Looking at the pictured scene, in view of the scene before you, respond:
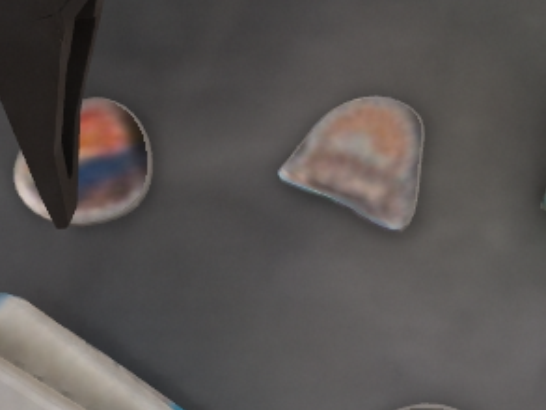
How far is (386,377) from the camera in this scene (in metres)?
0.367

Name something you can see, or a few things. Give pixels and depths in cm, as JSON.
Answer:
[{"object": "flat fan-shaped trinket", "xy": [362, 161], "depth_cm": 40.3}]

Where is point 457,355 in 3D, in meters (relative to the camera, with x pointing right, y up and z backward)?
(0.079, -0.064, -0.367)

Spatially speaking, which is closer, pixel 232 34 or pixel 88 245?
pixel 88 245

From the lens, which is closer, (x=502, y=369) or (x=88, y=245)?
(x=502, y=369)

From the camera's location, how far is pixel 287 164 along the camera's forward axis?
1.334 feet

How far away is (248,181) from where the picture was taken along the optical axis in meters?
0.410

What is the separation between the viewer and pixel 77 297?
0.397 meters

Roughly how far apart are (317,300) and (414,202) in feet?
0.207

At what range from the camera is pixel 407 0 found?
0.440 meters

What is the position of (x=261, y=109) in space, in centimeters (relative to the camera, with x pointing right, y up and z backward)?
(-0.5, 4.6, -42.4)

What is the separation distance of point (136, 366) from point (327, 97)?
15.5 centimetres

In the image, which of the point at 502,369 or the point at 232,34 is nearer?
the point at 502,369

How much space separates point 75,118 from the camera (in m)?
0.272

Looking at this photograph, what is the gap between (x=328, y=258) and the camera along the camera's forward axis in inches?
15.38

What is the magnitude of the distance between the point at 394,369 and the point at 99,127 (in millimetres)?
182

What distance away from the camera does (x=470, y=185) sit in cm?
39.7

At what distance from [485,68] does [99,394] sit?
9.31 inches
